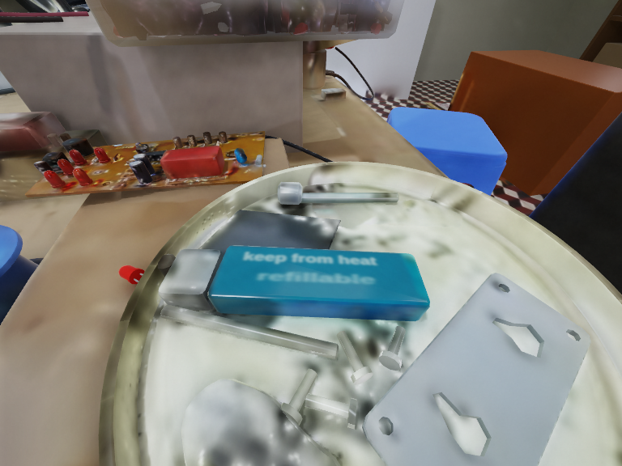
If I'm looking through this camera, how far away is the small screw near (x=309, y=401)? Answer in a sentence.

The small screw near (x=309, y=401) sits about 0.060 m away.

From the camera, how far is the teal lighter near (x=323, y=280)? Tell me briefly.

Around 0.075 m.

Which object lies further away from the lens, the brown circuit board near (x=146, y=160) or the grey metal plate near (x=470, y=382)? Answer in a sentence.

The brown circuit board sits farther back.

